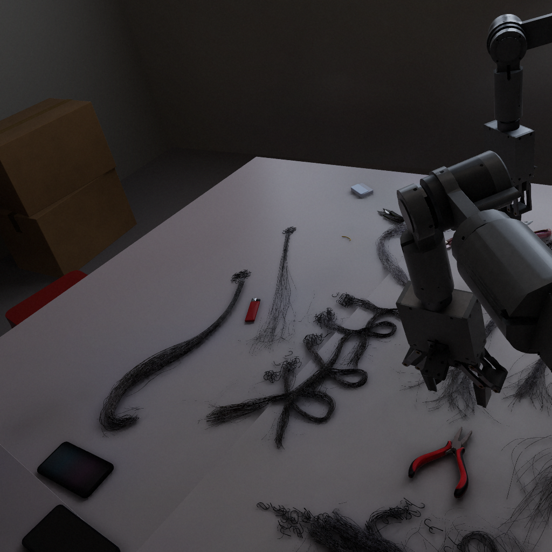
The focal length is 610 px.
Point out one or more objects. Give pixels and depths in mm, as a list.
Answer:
- phone [88,476]: 1028 mm

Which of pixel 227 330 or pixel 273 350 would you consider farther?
pixel 227 330

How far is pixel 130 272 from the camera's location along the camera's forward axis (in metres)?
1.571

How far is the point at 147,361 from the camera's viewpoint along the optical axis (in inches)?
48.70

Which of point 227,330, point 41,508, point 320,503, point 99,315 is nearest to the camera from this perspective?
point 320,503

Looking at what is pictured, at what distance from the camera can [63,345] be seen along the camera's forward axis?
1.369m

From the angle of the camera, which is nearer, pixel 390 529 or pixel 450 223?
pixel 450 223

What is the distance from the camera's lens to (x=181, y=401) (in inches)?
44.88

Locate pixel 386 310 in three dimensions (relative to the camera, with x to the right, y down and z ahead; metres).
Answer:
(0.218, 0.067, 1.192)

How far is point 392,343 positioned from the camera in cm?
112.8

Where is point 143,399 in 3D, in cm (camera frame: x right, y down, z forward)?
(-25.6, 23.8, 116.6)

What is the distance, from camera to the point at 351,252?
4.684ft

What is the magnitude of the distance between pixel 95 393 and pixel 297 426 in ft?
1.457

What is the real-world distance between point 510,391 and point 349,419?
26.4cm

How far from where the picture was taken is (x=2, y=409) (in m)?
1.232

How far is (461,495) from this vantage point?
83.8 centimetres

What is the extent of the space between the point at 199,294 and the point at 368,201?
1.712 feet

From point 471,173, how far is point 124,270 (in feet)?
3.778
